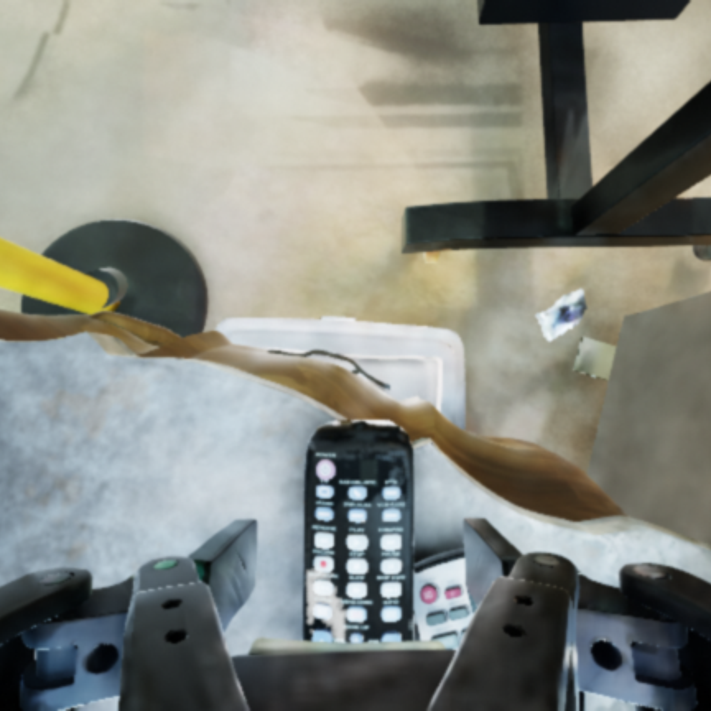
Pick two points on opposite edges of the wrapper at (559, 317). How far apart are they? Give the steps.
Physical size ≈ 10.4 cm
Opposite edges: (542, 330), (584, 299)
Size in the image = √((584 − 542)² + (330 − 299)²) = 52 px
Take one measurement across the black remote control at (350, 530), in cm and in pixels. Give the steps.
Physical size ≈ 4.8 cm
Opposite edges: (302, 530), (414, 530)
Size in the image = 414 − 302 = 112 px
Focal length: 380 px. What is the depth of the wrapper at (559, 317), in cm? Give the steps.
Depth = focal length × physical size / size in the image = 380 × 10.4 / 52 = 76.0 cm
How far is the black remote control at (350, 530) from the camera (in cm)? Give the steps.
Depth = focal length × physical size / size in the image = 380 × 4.8 / 112 = 16.3 cm
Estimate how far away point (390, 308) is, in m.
0.77
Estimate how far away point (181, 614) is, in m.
0.05
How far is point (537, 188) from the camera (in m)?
0.80
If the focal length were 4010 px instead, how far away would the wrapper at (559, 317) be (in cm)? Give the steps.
Depth = focal length × physical size / size in the image = 4010 × 10.4 / 52 = 802.0 cm
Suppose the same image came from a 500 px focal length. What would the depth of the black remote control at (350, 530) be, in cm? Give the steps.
Depth = focal length × physical size / size in the image = 500 × 4.8 / 112 = 21.4 cm
